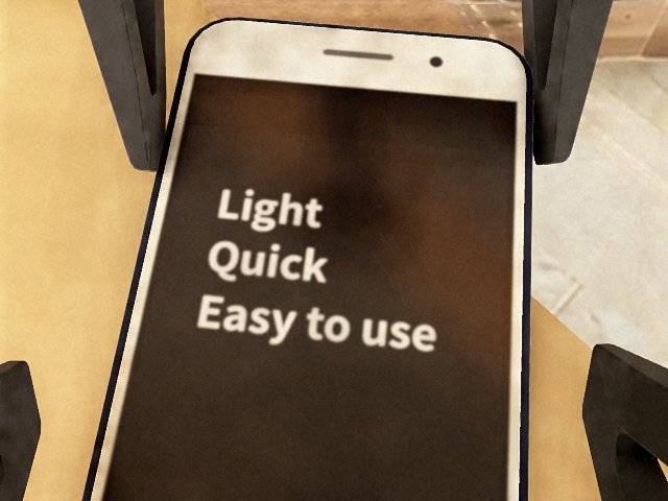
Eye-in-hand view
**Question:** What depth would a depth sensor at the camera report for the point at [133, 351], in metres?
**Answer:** 0.141

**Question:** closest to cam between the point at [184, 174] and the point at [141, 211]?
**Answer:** point at [184, 174]

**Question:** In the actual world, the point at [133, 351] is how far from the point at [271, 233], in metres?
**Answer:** 0.033

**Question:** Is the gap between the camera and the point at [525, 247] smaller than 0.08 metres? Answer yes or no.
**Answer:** No.

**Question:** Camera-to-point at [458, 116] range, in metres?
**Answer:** 0.160

